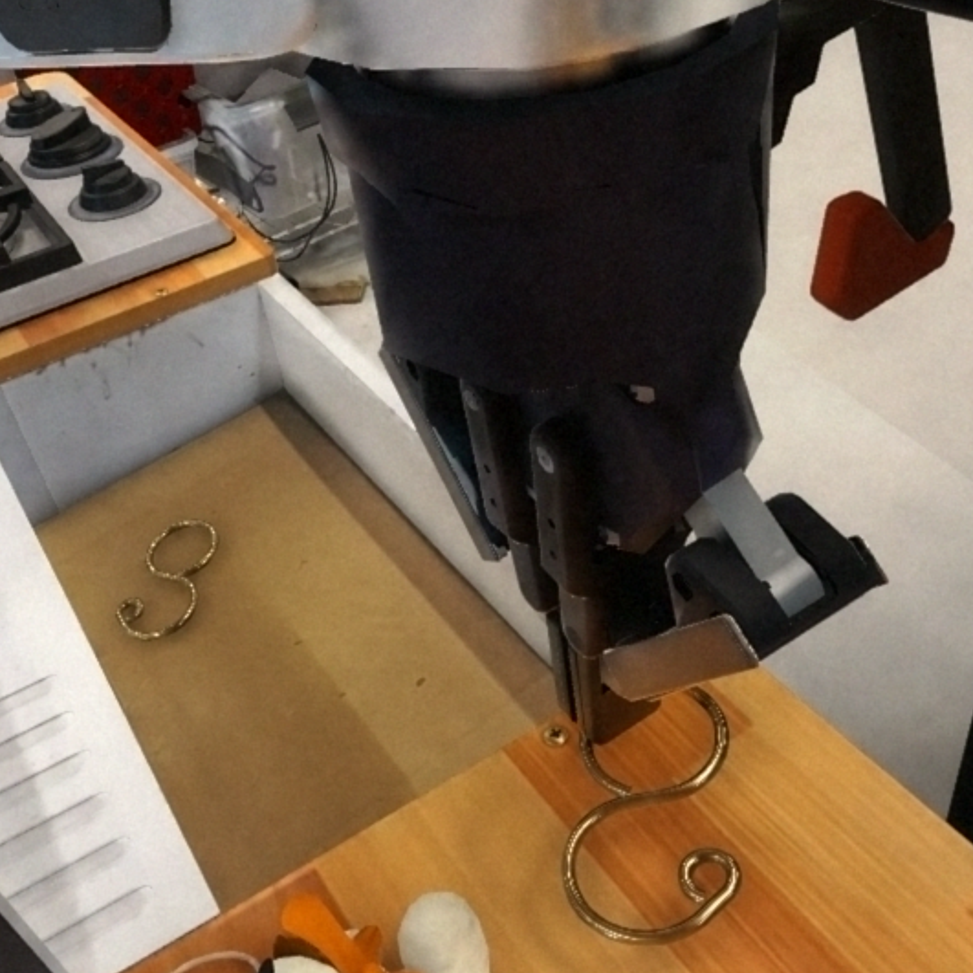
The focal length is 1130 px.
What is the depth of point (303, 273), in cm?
177.3
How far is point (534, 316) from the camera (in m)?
0.17
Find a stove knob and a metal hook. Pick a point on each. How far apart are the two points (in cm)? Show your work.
Stove knob: pixel (46, 145), depth ≈ 64.3 cm
Metal hook: pixel (623, 792), depth ≈ 27.0 cm
Difference in the image plane ≈ 38.3 cm
Depth difference = 64.3 − 27.0 = 37.3 cm
Distance = √(difference in the image plane² + depth difference²) = √(38.3² + 37.3²) = 53.5 cm
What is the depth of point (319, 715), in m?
0.46
